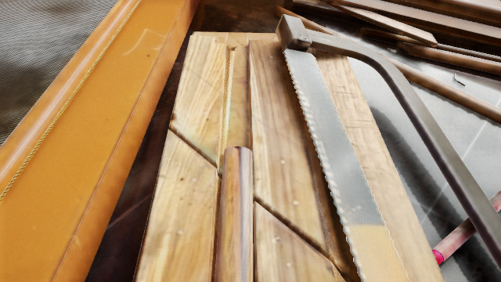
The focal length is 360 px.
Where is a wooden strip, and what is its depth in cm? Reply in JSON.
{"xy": [239, 263], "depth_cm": 17.1}
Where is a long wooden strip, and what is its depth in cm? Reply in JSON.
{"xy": [374, 17], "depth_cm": 42.5}
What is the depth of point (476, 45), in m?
0.408
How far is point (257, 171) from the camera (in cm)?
21.6
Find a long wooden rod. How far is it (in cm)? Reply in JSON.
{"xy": [481, 106], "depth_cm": 32.8}
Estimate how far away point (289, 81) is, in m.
0.284
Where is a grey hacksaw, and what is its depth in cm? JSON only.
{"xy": [311, 86], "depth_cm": 26.6}
